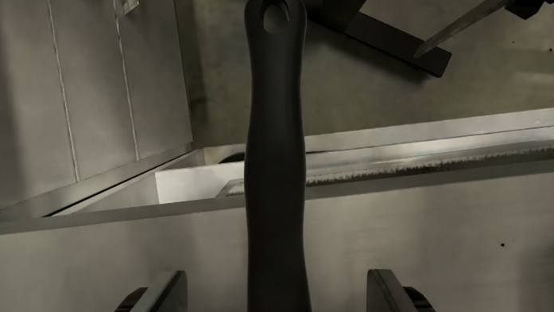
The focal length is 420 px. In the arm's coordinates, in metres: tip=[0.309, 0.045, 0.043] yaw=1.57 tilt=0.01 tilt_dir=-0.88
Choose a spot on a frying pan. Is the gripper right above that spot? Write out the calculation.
Frying pan: pixel (280, 123)
Spot straight below the gripper: (279, 247)
Error right in the image: about 0.001 m
Error up in the image: about 0.052 m
Image right, in the arm's axes = (cos(yaw), sin(yaw)) = (cos(1.57), sin(1.57)) = (0.001, 1.000)
Image up, in the arm's axes = (-sin(yaw), cos(yaw)) = (-1.000, 0.001)
Move = error right * image right + error up * image up = 0.001 * (0.001, 1.000) + 0.052 * (-1.000, 0.001) = (-0.052, 0.001) m
New position = tip + move = (0.309, 0.045) + (-0.052, 0.001) = (0.257, 0.046) m
Distance to move = sqrt((-0.052)^2 + 0.001^2) = 0.052 m
Lined up (within 0.02 m)? 0.052 >= 0.02, so no
